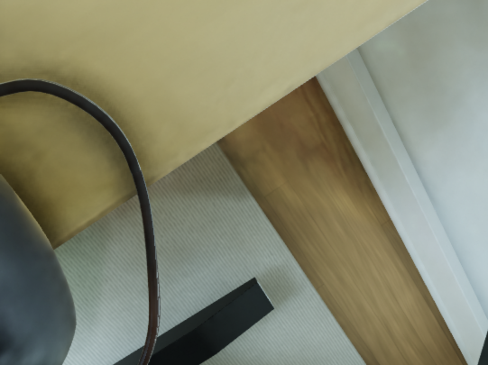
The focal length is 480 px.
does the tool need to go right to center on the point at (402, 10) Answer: Yes.
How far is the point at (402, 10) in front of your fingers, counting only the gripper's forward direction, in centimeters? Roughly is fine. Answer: 7 cm.
